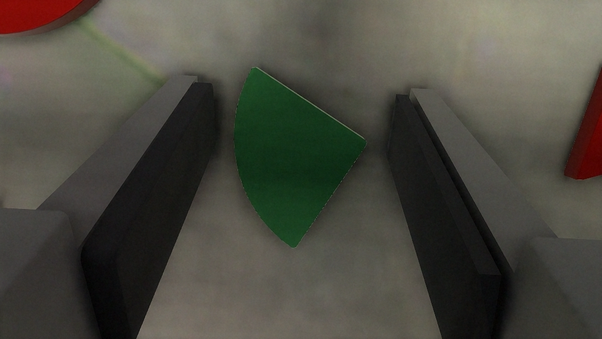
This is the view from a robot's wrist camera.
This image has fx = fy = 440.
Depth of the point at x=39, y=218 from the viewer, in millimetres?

About 35 mm.

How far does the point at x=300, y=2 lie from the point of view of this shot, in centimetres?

About 8.0 cm.

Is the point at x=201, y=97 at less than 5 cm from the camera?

Nope.

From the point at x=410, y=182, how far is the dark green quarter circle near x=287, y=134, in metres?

About 0.025 m.

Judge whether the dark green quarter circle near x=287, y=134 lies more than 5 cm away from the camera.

Yep.

